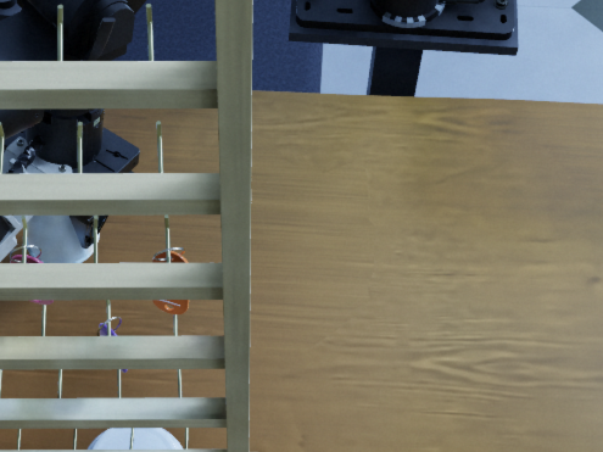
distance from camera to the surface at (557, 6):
2.2 m
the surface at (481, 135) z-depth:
1.2 m
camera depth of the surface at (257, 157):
1.2 m
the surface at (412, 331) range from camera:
1.1 m
